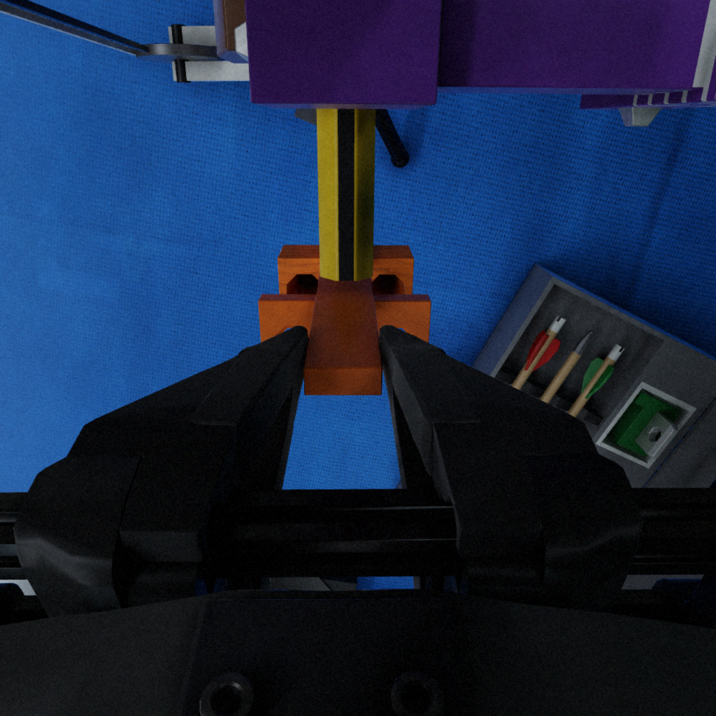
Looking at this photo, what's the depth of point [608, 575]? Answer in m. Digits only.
0.080

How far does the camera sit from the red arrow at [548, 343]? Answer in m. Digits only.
0.433

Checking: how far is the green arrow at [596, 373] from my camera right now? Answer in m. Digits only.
0.447

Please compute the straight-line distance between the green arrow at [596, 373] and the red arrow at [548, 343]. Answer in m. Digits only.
0.050

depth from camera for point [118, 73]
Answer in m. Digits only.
0.395

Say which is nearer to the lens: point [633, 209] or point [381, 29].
point [381, 29]

